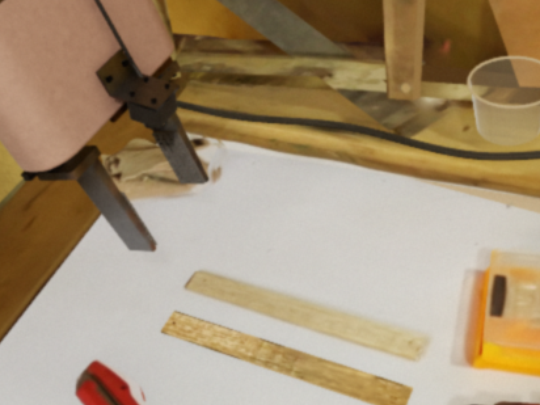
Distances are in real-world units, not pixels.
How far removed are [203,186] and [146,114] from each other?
0.25 metres

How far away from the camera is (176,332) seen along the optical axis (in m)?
0.59

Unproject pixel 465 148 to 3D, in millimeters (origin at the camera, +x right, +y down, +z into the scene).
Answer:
(181, -50, 676)

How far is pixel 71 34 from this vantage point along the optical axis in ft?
1.44

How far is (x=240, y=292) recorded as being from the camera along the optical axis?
0.61 m

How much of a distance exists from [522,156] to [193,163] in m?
0.29

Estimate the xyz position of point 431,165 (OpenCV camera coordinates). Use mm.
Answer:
(148, -33, 667)

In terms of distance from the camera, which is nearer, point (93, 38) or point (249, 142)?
point (93, 38)

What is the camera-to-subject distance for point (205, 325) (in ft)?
1.95

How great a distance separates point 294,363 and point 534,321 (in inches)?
6.97

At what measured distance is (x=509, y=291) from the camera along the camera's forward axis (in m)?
0.54

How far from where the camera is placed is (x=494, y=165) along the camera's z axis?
65.4 cm

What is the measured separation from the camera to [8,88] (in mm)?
409

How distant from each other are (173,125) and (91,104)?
90 mm

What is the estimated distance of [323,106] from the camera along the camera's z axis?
29.83 inches

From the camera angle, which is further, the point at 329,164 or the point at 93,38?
the point at 329,164

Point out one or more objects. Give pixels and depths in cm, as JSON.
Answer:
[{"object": "thin tan wooden strip", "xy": [265, 353], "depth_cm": 56.4}, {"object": "clear plastic cup", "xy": [514, 83], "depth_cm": 69.2}]

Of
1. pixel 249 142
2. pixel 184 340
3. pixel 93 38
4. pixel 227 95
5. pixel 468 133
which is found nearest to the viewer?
pixel 93 38
